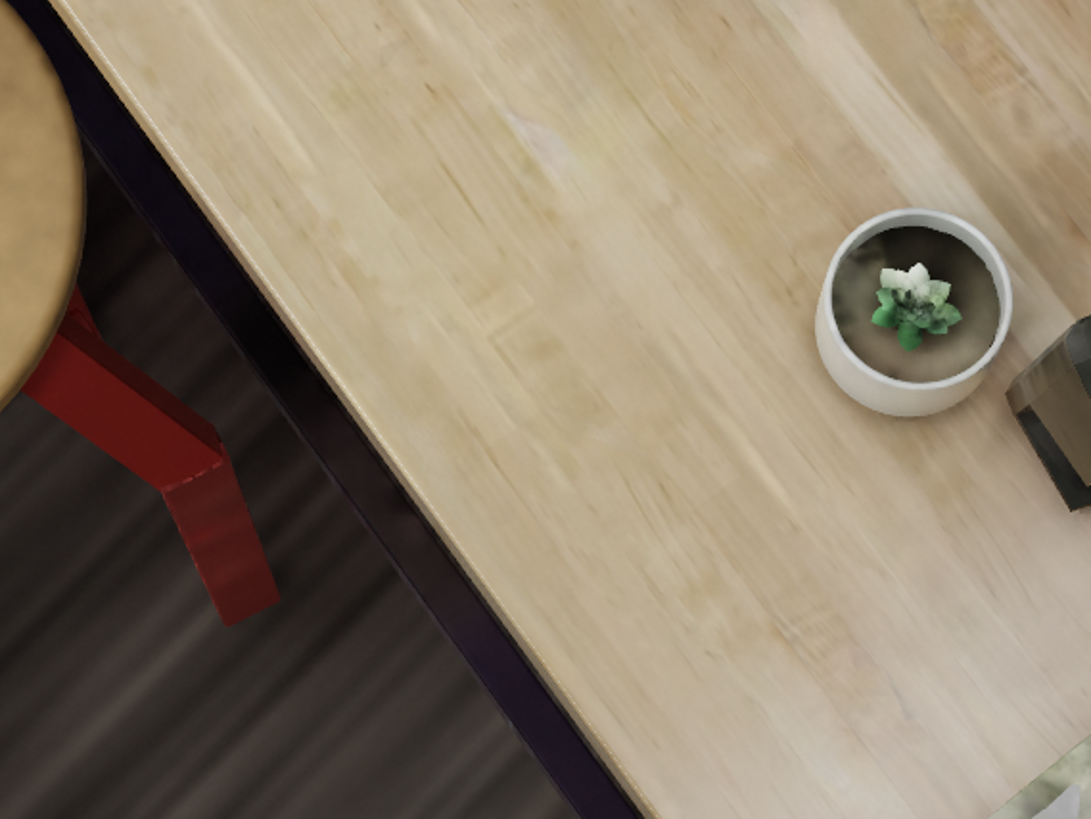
The z-distance from the camera to the small white pot is 1.6 m.
